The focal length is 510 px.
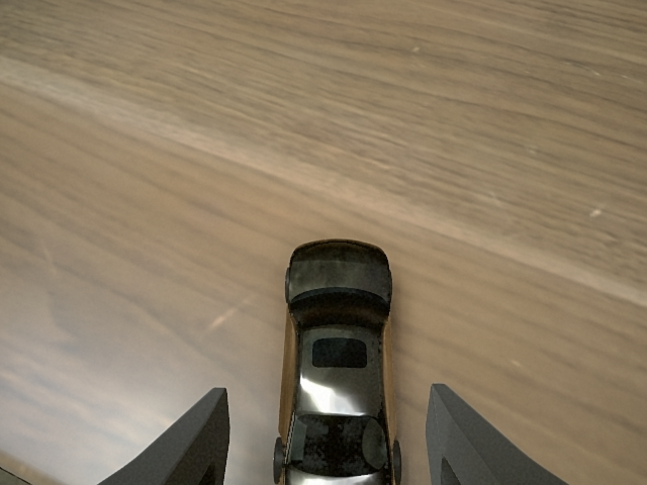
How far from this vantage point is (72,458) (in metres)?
0.128

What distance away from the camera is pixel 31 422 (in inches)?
5.22

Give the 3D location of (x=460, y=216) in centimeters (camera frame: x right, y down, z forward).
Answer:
(4.4, -0.8, 16.5)

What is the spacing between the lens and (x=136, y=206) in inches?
6.56

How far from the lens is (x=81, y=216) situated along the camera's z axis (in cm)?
16.5

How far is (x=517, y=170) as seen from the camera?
0.174 m

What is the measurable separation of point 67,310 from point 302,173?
0.274ft

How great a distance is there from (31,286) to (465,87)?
0.163 meters

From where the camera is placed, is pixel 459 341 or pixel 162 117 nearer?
pixel 459 341

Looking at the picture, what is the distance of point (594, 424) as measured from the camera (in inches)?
5.22

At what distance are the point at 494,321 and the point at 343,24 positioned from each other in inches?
5.40

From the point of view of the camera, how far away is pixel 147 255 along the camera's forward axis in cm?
15.8

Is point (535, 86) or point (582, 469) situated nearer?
point (582, 469)

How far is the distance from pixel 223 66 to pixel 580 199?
13.8 centimetres

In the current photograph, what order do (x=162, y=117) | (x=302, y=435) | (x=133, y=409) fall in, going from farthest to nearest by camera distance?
(x=162, y=117) > (x=133, y=409) > (x=302, y=435)

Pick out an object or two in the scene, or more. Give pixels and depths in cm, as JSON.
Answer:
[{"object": "black toy car", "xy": [326, 294], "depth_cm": 13.4}]

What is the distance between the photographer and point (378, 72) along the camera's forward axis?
0.652 ft

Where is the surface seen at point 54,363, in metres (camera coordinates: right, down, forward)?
(-0.074, 0.033, 0.140)
